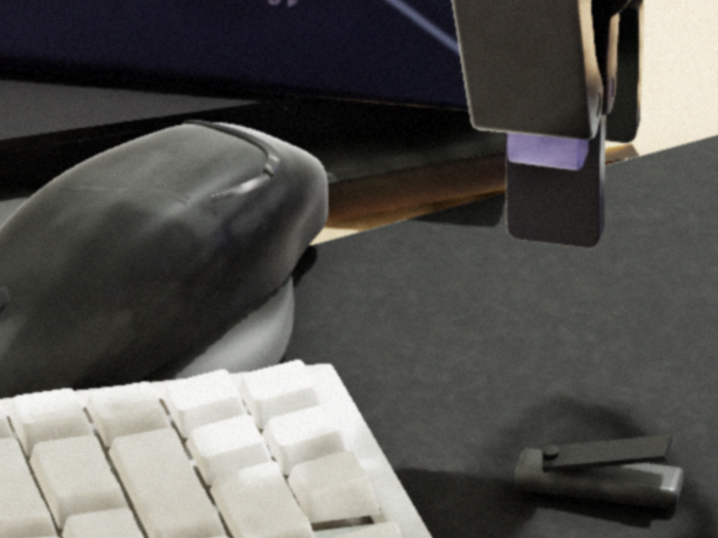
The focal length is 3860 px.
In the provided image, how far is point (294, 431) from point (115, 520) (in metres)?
0.058

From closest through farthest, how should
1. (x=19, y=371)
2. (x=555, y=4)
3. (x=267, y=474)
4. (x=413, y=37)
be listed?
(x=555, y=4)
(x=267, y=474)
(x=19, y=371)
(x=413, y=37)

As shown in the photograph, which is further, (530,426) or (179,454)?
(530,426)

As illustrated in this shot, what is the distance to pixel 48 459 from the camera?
35.27 inches

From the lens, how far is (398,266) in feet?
3.361

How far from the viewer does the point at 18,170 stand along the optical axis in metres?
1.036

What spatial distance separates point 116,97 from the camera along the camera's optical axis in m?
1.045

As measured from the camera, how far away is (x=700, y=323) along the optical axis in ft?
3.276

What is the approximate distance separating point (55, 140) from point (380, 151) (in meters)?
0.089

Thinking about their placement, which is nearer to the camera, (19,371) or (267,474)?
(267,474)

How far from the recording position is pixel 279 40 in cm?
103.9

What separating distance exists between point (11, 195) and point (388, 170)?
10.2 centimetres

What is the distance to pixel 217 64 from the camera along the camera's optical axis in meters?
1.042

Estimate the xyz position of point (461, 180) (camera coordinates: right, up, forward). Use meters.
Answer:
(0.028, 0.024, 1.053)

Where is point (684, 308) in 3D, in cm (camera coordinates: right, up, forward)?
(8.5, -1.0, 100.4)

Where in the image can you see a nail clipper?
(621, 465)

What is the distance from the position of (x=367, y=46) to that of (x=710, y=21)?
140mm

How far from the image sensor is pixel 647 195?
104.9 centimetres
